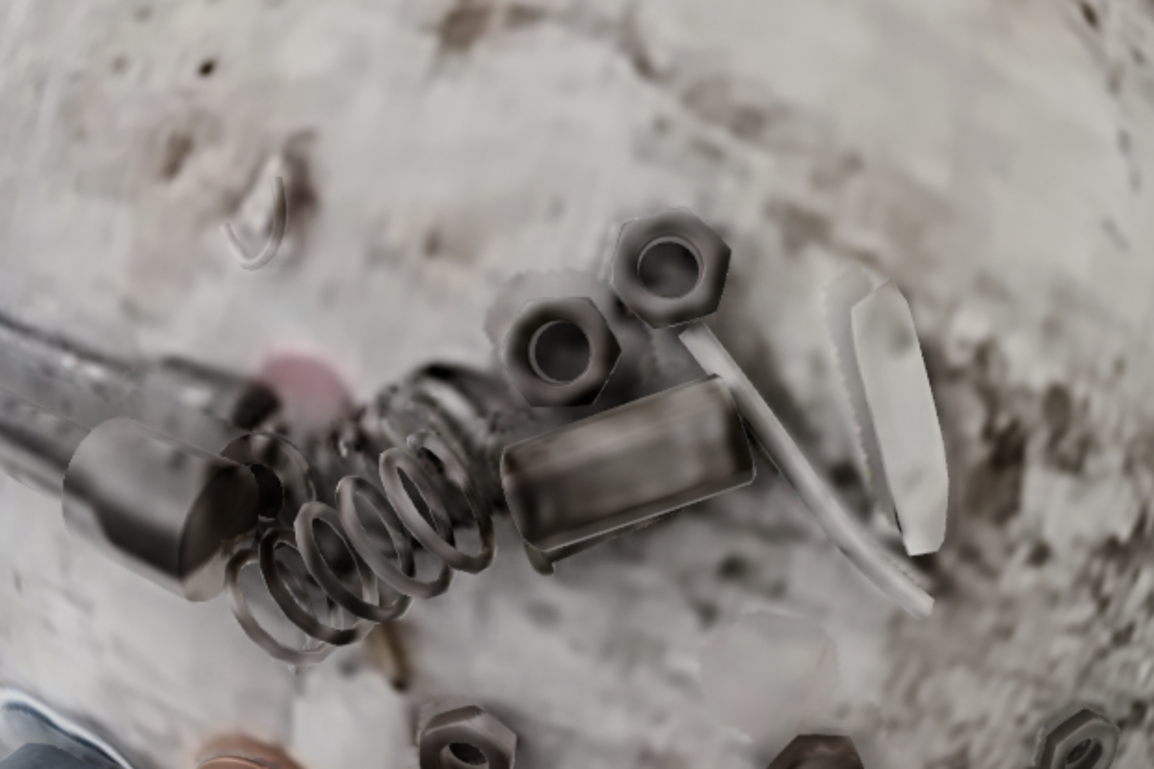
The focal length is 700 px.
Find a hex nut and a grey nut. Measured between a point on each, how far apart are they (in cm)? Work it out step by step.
Hex nut: pixel (707, 301), depth: about 8.0 cm
Grey nut: pixel (1097, 760), depth: about 9.1 cm
Offset across the image: about 9.7 cm
Depth offset = 9.1 - 8.0 = 1.1 cm
Straight-line distance = sqrt(offset across the image^2 + depth offset^2) = sqrt(9.7^2 + 1.1^2) = 9.8 cm
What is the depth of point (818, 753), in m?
0.090
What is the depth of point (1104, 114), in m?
0.078
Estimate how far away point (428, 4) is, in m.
0.080
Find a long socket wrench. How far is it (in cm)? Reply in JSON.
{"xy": [151, 496], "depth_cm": 7.1}
